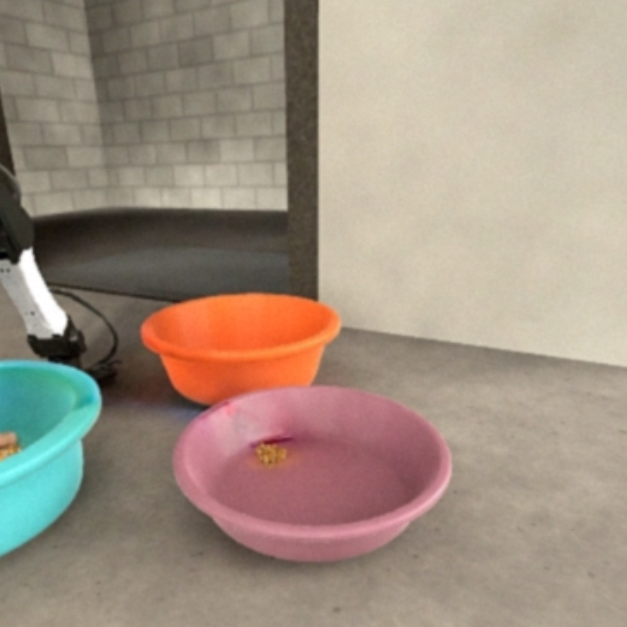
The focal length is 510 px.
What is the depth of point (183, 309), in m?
1.19
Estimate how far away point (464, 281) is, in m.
1.22
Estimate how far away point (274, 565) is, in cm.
60.4
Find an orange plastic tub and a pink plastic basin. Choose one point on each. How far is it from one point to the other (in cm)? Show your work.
Orange plastic tub: pixel (288, 333), depth ≈ 121.7 cm
Pink plastic basin: pixel (348, 446), depth ≈ 83.4 cm
Difference in the image plane ≈ 20.6 cm
Depth difference = 121.7 - 83.4 = 38.3 cm
Straight-line distance = sqrt(difference in the image plane^2 + depth difference^2) = sqrt(20.6^2 + 38.3^2) = 43.5 cm
